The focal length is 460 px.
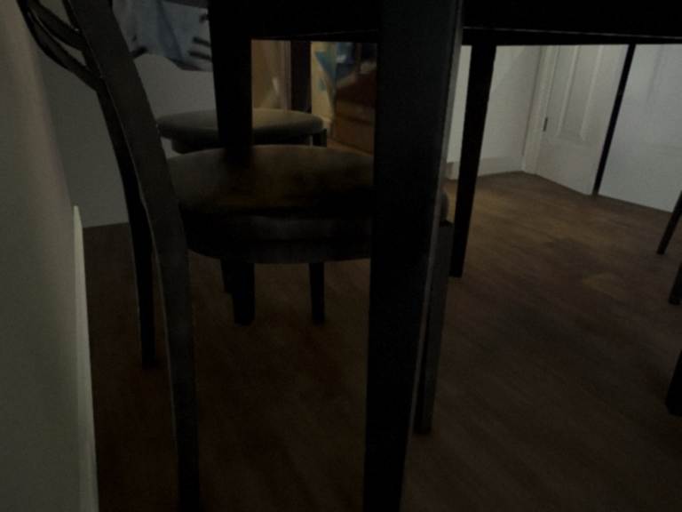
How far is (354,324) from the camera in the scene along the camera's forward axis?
117.2 centimetres

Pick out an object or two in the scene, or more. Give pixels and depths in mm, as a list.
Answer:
- chair (242, 218): 558 mm

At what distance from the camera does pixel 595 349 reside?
1092 mm

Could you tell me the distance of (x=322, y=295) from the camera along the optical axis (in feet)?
3.757

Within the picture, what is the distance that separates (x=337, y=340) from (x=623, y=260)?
1.118 metres

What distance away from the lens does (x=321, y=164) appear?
779mm

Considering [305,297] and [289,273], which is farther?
[289,273]

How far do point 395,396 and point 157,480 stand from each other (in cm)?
48.4

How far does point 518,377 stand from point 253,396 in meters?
0.563

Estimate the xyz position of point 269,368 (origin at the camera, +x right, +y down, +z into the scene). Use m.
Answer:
(-0.156, 0.245, 0.999)

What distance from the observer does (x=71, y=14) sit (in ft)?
2.340

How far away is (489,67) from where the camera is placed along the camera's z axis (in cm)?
116.0

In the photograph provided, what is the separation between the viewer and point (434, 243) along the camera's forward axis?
0.437m

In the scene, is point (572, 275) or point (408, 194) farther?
point (572, 275)

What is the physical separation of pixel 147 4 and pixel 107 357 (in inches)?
43.12

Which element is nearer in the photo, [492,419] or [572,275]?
[492,419]

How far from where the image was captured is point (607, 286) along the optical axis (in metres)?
1.400

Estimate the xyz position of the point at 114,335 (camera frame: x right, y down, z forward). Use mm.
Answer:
(-544, 191, 1100)
